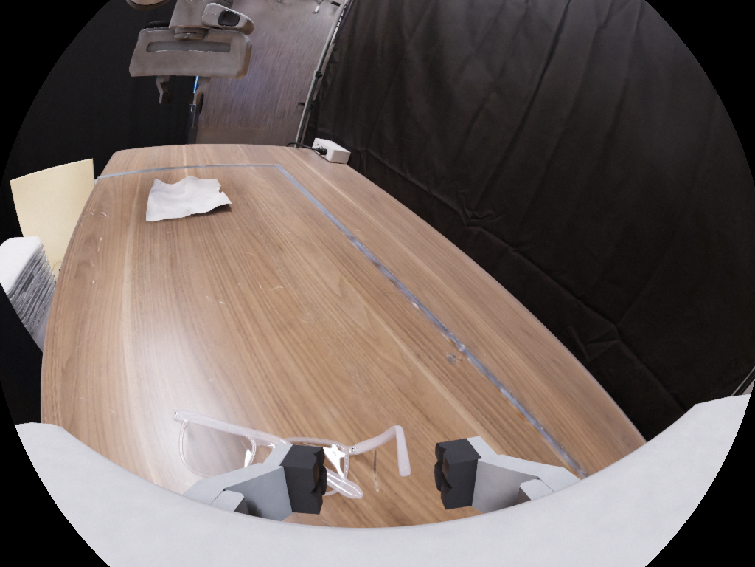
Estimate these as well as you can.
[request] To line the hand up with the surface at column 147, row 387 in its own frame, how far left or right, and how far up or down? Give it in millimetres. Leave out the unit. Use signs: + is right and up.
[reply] -194, -18
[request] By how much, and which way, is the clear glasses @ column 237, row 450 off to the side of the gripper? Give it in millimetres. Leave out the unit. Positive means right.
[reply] -105
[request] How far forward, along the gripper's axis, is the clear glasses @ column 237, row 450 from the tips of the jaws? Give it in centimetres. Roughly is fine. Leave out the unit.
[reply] 9
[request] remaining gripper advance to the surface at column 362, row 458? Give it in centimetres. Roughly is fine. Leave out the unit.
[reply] 12
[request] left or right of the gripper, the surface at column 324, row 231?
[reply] left
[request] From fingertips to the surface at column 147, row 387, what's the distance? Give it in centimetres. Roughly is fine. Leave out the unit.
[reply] 21
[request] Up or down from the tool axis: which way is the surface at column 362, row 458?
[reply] down
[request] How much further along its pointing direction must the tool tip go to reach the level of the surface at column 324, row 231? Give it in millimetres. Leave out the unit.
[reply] 349
